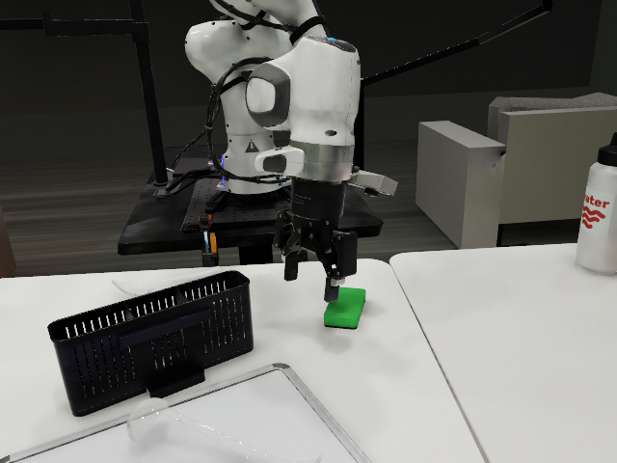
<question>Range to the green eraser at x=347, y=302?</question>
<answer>Around 84.2 centimeters</answer>
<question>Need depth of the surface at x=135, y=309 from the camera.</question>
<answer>Around 69.5 centimeters</answer>
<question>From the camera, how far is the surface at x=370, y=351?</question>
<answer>Around 74.5 centimeters</answer>
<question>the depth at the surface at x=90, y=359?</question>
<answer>Around 62.0 centimeters</answer>
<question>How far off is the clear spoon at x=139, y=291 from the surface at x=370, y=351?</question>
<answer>Around 46.1 centimeters</answer>
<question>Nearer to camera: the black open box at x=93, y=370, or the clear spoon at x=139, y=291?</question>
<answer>The black open box</answer>
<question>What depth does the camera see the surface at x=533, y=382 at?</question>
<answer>Around 66.8 centimeters</answer>
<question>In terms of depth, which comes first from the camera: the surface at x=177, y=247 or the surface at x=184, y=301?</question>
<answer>The surface at x=184, y=301</answer>
